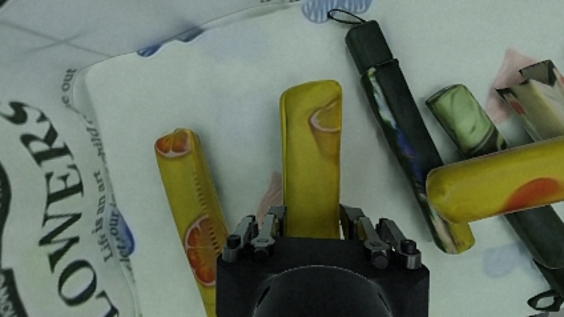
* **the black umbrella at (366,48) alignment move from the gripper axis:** 0.05 m right / 0.15 m up.
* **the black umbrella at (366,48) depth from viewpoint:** 0.27 m.
